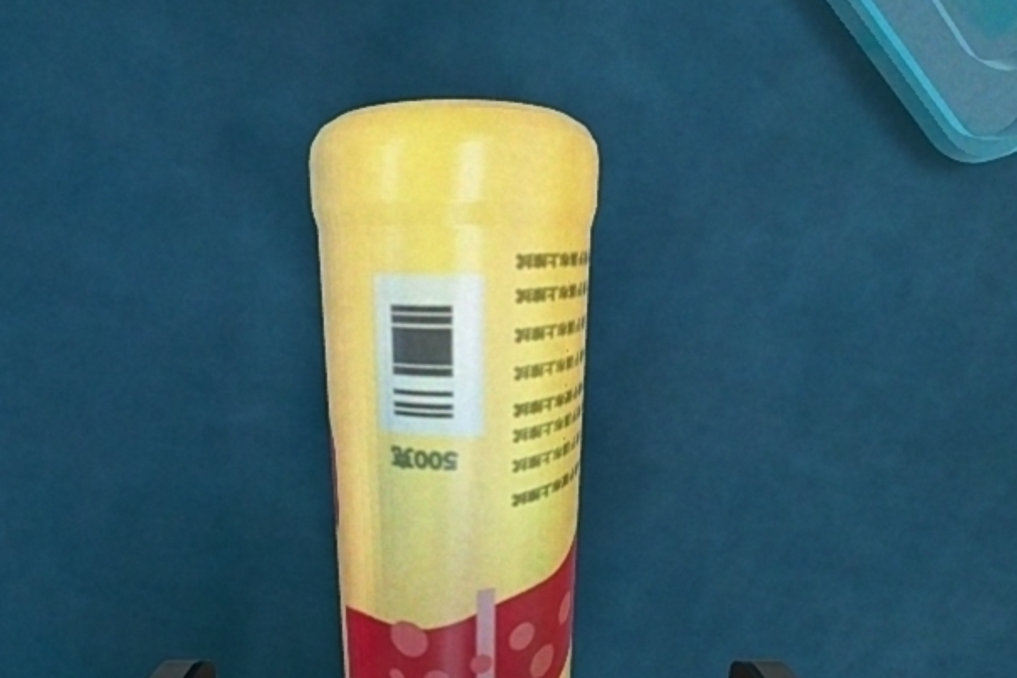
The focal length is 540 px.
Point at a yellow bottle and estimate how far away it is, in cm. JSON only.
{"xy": [429, 182], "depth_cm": 8.7}
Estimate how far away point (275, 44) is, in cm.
13.5
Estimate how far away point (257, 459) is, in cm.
15.8
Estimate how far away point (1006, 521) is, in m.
0.18
